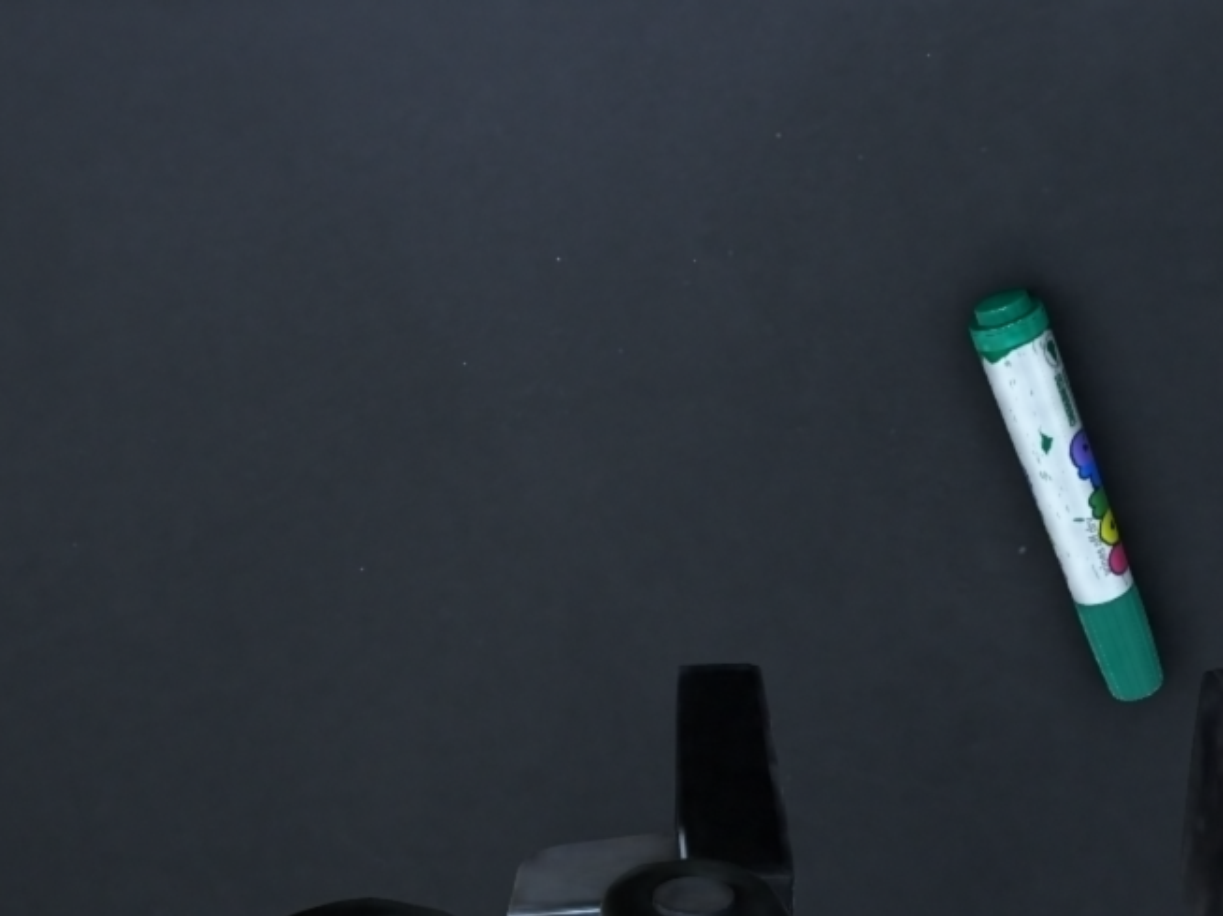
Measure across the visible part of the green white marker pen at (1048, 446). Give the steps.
Actual size ≈ 8.9 cm
Edges: (997, 292), (1101, 603)
Apparent size = sqrt((1101 - 997)^2 + (603 - 292)^2) = 328 px
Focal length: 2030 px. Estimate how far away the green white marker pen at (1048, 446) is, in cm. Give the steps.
Depth = focal length * actual size / apparent size = 2030 * 8.9 / 328 = 55.1 cm
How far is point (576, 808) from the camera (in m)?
0.63
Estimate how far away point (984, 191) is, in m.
0.52
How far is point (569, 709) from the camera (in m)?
0.61
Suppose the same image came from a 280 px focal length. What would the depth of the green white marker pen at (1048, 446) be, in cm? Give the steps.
Depth = focal length * actual size / apparent size = 280 * 8.9 / 328 = 7.6 cm
